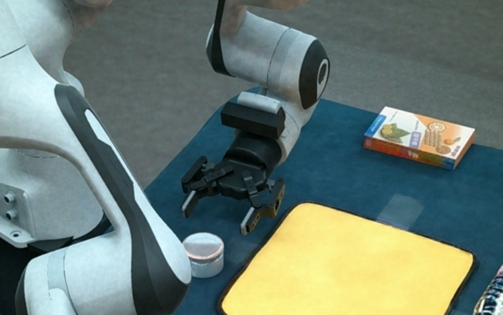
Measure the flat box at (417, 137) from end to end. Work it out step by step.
Real span: about 15.9 cm
Edges: (370, 126), (467, 150)
Span in the image = sqrt((467 - 370)^2 + (150 - 126)^2) = 100 px
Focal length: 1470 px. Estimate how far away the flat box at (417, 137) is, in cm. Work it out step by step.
Depth = focal length * real span / span in the image = 1470 * 15.9 / 100 = 233.7 cm
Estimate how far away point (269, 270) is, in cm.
208.7
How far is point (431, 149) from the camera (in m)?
2.301
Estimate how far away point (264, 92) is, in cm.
221.7
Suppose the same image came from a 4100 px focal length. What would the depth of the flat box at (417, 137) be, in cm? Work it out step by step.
Depth = focal length * real span / span in the image = 4100 * 15.9 / 100 = 651.9 cm
